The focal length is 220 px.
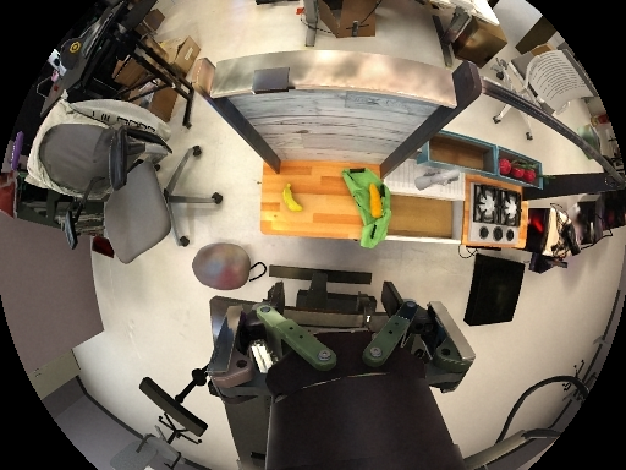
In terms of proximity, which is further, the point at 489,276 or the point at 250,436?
the point at 489,276

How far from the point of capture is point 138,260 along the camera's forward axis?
1408 mm

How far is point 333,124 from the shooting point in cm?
39.2

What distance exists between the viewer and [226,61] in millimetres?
216

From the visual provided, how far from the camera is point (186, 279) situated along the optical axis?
1.38 metres

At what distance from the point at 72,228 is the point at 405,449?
1270 mm

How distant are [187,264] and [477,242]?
1.67m

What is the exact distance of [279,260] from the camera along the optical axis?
1312 mm

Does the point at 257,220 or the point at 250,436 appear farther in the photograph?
the point at 257,220

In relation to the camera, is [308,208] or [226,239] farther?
[226,239]

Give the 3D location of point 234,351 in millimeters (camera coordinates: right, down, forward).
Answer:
(-41, 61, 99)

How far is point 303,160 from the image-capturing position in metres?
0.68

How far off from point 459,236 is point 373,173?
1.334 ft

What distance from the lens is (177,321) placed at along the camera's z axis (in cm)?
142.4

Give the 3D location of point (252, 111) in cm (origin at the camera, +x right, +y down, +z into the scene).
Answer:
(-10.7, -21.8, 33.7)

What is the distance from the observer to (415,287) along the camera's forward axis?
1.27m

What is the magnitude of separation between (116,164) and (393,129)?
2.864 ft
